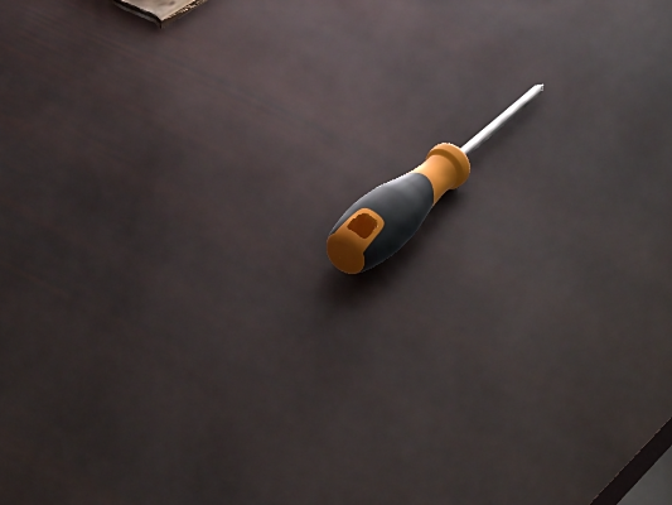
depth of the point at (430, 503) (millimeters) = 1015
point-to-point distance the point at (430, 503)–the point at (575, 239) (millimeters) = 218
the point at (187, 485) / the point at (272, 115) distance (millimeters) = 305
the point at (199, 17) camera range (millimeters) = 1333
depth at the point at (272, 115) (millimeters) = 1253
